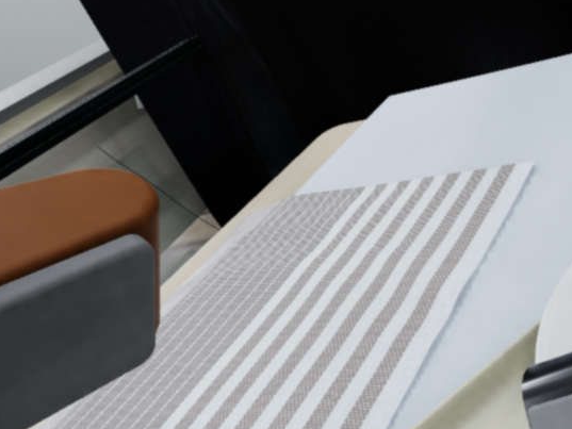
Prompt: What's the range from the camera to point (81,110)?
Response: 134 centimetres

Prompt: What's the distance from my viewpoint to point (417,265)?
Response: 42 centimetres

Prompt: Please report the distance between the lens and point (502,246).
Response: 40 centimetres

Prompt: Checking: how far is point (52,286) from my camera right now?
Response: 9 centimetres

